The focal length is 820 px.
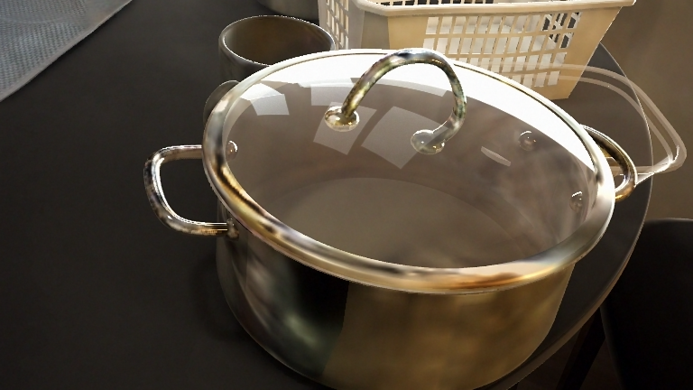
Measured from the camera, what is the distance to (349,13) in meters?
0.733

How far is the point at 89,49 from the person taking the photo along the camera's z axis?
31.48 inches

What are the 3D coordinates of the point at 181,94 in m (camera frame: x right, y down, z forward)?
(-0.151, -0.092, 0.750)

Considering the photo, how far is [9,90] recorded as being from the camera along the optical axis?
0.721 meters

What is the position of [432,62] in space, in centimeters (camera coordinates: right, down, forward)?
(5.0, -7.7, 47.9)

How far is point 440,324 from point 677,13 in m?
1.103

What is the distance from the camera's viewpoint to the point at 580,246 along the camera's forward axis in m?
0.451

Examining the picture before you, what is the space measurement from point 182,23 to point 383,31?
266 millimetres

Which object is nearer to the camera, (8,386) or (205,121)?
(8,386)

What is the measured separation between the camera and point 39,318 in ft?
1.695

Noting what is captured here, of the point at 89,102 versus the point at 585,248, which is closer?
the point at 585,248

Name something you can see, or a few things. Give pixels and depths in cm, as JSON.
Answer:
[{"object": "steel pot", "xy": [407, 329], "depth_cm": 44.5}]

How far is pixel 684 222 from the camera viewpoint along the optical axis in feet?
3.837

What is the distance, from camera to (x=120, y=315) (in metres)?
0.526

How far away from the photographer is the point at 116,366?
0.493m

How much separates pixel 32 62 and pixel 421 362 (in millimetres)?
497

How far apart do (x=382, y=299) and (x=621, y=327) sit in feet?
2.134

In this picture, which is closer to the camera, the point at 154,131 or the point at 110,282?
the point at 110,282
